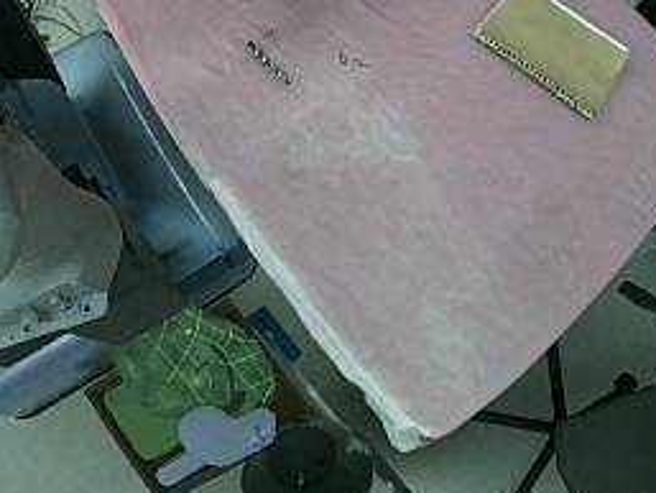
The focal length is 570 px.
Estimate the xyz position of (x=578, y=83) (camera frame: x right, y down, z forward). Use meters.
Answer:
(0.366, -0.222, 0.741)

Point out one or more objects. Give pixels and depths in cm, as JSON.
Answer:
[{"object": "brown spiral notebook", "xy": [519, 29], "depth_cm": 75.4}, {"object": "green checked cloth", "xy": [213, 369], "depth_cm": 97.2}, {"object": "black round container", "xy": [299, 466], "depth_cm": 127.4}]

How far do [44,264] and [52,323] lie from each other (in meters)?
0.13

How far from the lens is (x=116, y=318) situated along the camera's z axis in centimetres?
74.4

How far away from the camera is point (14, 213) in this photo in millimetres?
281

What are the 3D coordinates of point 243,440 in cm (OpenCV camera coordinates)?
(-14.3, 34.6, 95.6)

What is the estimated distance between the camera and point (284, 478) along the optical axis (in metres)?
1.26

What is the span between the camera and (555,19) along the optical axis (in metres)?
0.77

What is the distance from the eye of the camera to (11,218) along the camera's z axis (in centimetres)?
27.8

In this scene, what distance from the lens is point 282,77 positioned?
0.70 m

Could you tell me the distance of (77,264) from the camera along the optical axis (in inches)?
20.71

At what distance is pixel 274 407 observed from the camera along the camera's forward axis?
47.28 inches

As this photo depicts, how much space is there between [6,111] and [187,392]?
555 millimetres
